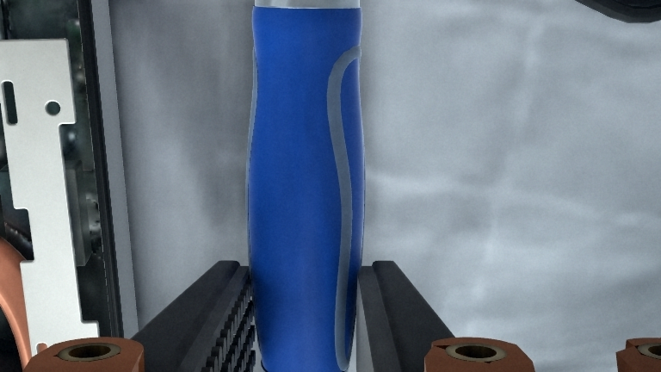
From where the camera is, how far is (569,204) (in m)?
0.178

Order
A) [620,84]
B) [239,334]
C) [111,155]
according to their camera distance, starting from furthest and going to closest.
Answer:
[620,84]
[111,155]
[239,334]

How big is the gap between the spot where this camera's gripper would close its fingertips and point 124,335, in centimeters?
3.8

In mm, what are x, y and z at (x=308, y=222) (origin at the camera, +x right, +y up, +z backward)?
(-4, -6, -131)

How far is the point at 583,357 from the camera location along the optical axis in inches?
7.50

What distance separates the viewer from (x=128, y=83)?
161mm

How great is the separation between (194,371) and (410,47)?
3.84 inches

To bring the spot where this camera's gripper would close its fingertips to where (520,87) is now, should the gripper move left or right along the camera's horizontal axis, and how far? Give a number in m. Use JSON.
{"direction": "right", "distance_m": 0.046}

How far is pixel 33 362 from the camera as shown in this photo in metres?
0.073

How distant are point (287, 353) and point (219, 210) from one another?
0.043 m

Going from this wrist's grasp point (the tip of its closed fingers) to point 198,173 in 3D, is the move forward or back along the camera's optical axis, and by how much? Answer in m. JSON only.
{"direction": "forward", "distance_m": 0.021}

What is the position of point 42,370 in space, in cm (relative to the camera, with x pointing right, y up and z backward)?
(-2.6, -1.7, -7.0)

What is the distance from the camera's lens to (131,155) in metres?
0.165

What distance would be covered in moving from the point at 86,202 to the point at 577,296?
0.115 meters

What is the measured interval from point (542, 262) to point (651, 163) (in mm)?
33

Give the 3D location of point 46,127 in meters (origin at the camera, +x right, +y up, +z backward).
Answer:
(-0.051, 0.010, -0.139)

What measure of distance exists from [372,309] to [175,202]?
70mm

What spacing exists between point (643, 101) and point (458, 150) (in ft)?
0.141

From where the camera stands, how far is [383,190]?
0.173 m

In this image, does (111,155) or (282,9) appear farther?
(111,155)

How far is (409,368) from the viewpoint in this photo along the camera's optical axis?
0.280ft

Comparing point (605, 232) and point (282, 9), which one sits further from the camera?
point (605, 232)

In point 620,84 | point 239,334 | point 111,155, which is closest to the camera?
point 239,334

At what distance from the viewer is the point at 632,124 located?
0.572ft

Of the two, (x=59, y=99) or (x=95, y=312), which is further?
(x=95, y=312)

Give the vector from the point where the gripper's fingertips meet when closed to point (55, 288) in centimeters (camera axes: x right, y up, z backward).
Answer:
(-4.8, 0.6, -0.1)

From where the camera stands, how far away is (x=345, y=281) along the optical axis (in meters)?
0.137
